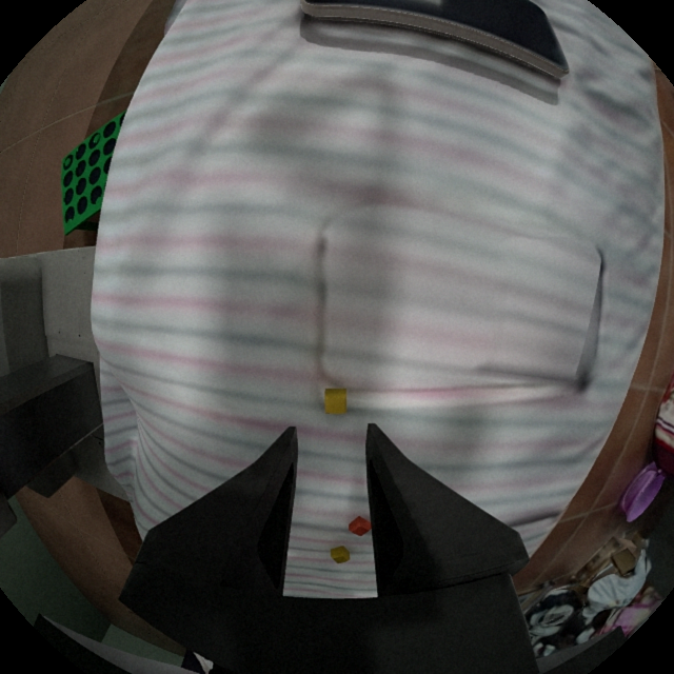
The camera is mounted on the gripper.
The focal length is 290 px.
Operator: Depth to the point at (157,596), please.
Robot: 2.8 cm
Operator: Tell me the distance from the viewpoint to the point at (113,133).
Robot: 37.2 cm
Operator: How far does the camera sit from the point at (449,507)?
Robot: 5.1 cm
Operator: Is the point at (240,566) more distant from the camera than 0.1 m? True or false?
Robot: false
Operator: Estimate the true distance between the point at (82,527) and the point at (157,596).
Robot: 172.2 cm
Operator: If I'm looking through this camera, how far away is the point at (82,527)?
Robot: 81.2 cm
